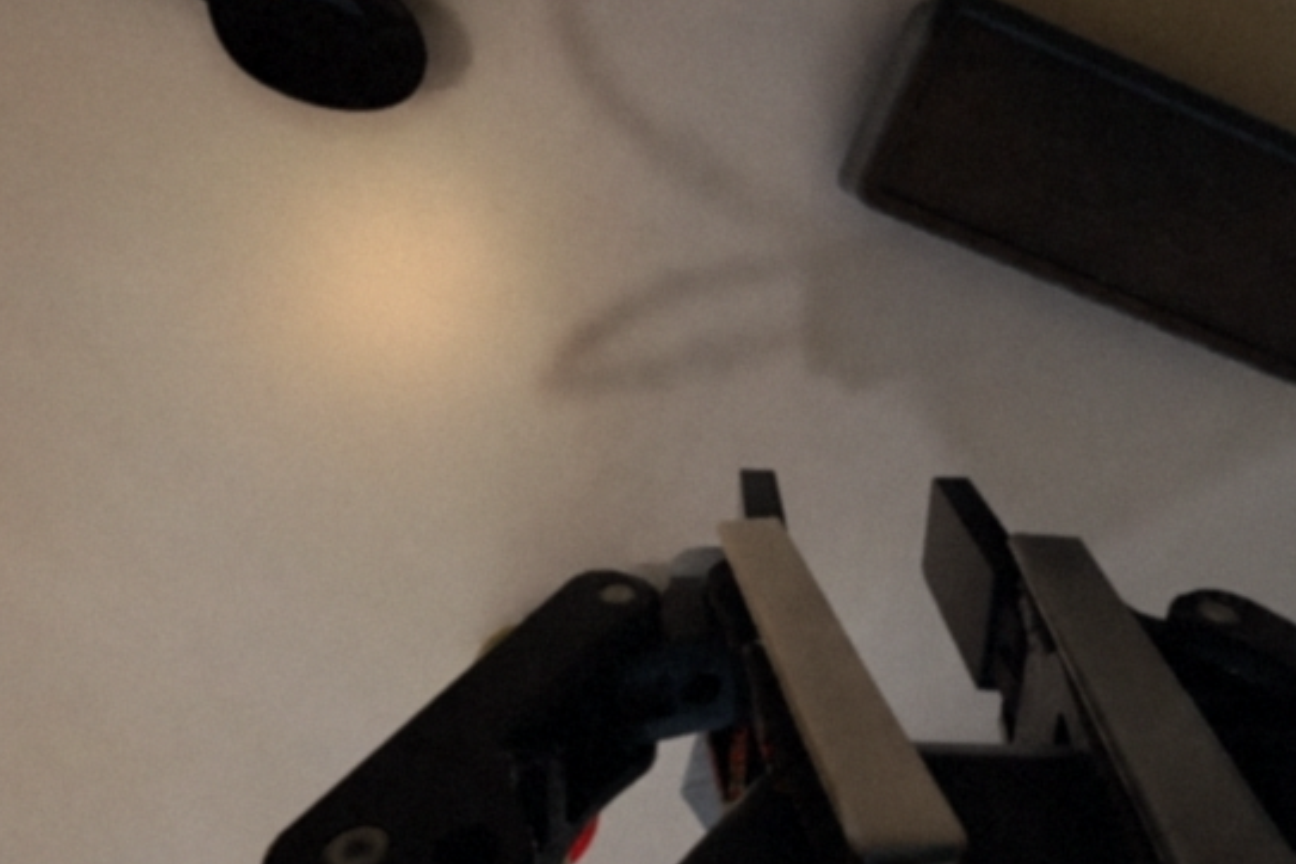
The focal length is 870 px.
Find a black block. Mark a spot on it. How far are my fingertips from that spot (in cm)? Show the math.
Where the fingertips would meet: at (848, 518), depth ≈ 17.0 cm
Black block: at (1118, 184), depth ≈ 20.0 cm
Ahead = object depth - fingertip depth = 20.0 - 17.0 = 3.0 cm
Right of the fingertips ≈ 6.8 cm
Down from the fingertips ≈ -7.2 cm
Distance = √(ahead² + right² + down²) = √(3.0² + 6.8² + (-7.2)²) = 10.3 cm
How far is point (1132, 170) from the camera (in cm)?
20.0
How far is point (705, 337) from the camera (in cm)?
24.1
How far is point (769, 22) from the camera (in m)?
0.22
